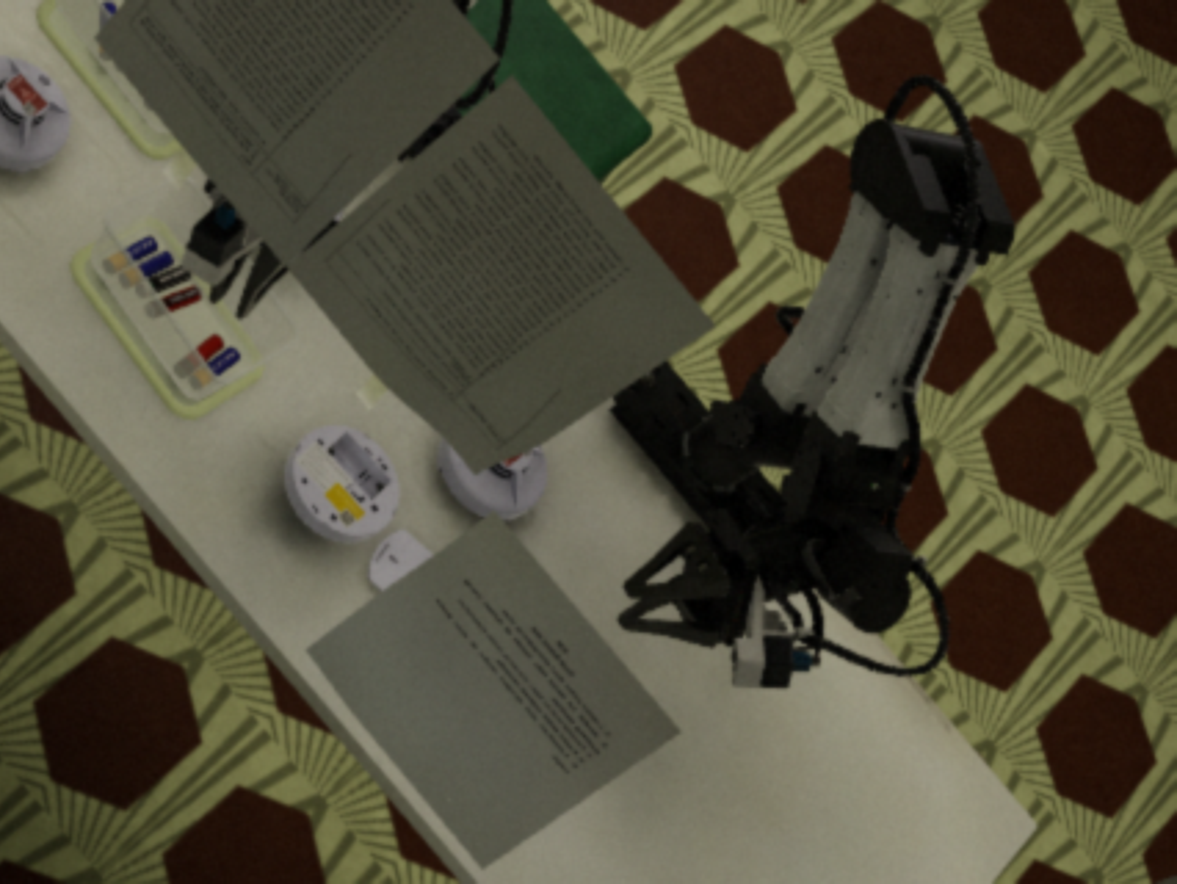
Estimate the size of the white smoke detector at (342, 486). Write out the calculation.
Real size ≈ 9.6 cm
Opposite edges: (298, 442), (383, 527)
Size in the image = √((383 - 298)² + (527 - 442)²) = 120 px
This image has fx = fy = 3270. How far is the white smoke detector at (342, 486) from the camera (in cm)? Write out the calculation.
Depth = focal length · real size / size in the image = 3270 · 9.6 / 120 = 261.6 cm
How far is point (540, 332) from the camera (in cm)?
214.8
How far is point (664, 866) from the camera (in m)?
2.667
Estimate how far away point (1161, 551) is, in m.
4.208
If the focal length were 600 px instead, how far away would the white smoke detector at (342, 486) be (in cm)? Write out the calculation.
Depth = focal length · real size / size in the image = 600 · 9.6 / 120 = 48.0 cm
